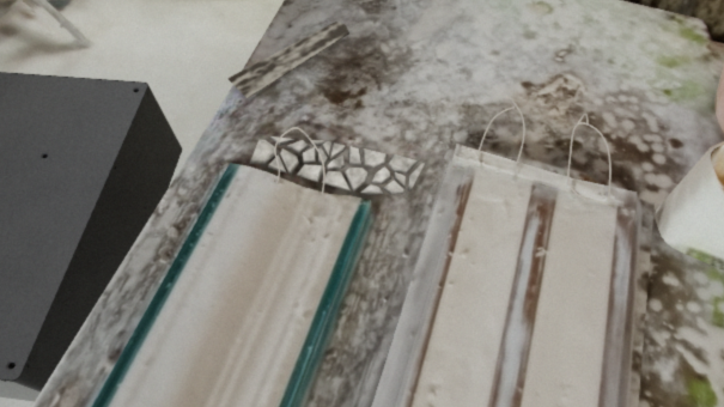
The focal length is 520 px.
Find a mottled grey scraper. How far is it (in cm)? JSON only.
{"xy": [273, 62], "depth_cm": 53.9}
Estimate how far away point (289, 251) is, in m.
0.426
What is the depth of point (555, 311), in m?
0.380
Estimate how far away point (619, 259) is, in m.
0.399
